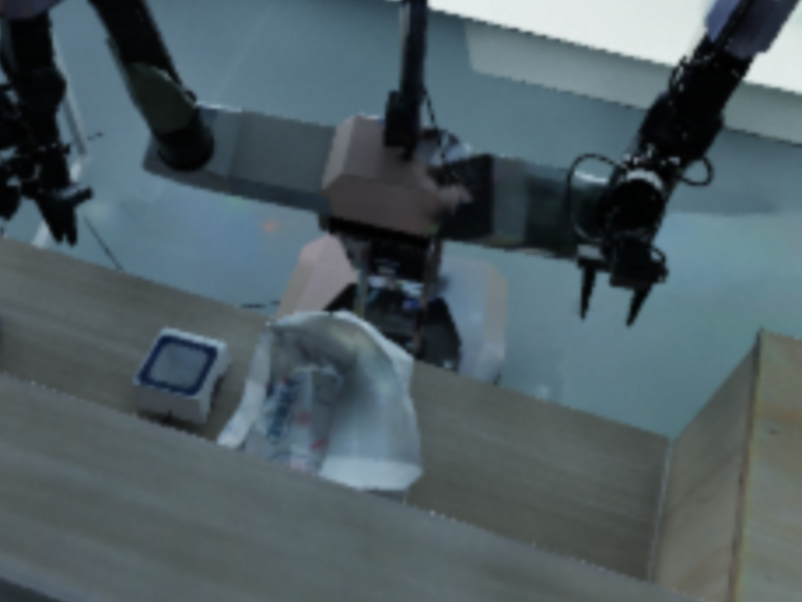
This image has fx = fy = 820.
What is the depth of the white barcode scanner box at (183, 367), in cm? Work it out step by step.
True span ~ 11.7 cm
Edges: (164, 414), (197, 336)
Apparent span = sqrt((197 - 164)**2 + (414 - 336)**2) = 85 px
Distance from the camera = focal length * true span / apparent span = 820 * 11.7 / 85 = 112.9 cm
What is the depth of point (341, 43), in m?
2.63
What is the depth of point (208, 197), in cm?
230.4
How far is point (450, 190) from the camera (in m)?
1.25
